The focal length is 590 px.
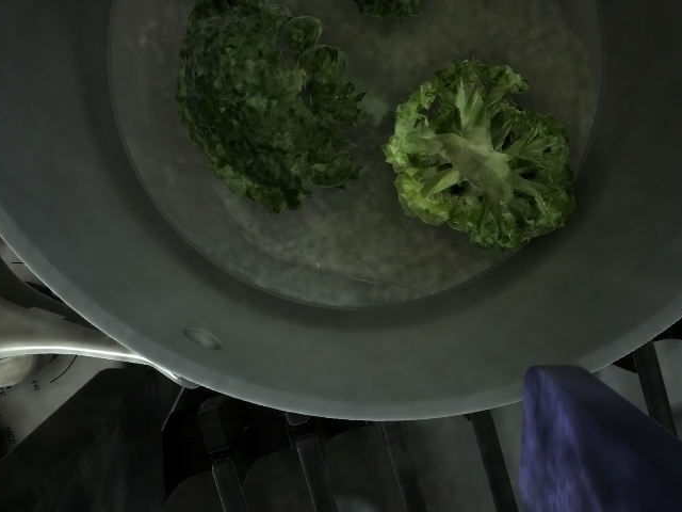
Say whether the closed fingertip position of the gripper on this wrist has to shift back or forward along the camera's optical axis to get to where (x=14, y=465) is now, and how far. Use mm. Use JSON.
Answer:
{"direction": "back", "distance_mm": 32}

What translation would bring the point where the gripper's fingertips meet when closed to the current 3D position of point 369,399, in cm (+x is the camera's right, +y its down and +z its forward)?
(0.6, 0.6, 4.3)

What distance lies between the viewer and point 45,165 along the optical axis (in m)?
0.151

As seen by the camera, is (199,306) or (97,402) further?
(199,306)

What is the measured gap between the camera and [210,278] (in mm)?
204

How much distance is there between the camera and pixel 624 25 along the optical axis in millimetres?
206

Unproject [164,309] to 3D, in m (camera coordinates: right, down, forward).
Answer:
(-0.044, 0.013, 0.146)

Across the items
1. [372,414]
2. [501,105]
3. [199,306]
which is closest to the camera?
[372,414]

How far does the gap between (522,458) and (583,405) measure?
2.1 centimetres

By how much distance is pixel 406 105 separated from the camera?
7.74 inches

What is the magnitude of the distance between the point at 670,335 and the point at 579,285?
0.434ft

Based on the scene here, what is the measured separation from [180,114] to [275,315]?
74 mm

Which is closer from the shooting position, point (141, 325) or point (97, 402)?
point (97, 402)

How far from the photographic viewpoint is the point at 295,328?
19.4cm

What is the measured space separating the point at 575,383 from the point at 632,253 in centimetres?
10.2

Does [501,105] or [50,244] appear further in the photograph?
[501,105]

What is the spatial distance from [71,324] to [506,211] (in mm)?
135

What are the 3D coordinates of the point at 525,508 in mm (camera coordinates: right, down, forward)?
(25, 34, 79)

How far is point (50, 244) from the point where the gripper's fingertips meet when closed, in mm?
82

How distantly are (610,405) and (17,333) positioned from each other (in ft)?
0.388

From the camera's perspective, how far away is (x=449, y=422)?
0.988 ft

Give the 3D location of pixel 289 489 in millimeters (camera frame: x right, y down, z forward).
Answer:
(-26, 119, 300)

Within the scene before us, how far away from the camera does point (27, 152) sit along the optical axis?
0.475 feet

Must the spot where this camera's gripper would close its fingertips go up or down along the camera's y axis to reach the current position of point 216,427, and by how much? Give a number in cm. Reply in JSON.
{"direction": "down", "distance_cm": 4.5}

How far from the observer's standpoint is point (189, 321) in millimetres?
149

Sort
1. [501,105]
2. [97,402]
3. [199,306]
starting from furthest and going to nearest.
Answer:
[501,105] > [199,306] > [97,402]

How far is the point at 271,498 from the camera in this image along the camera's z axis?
298 millimetres
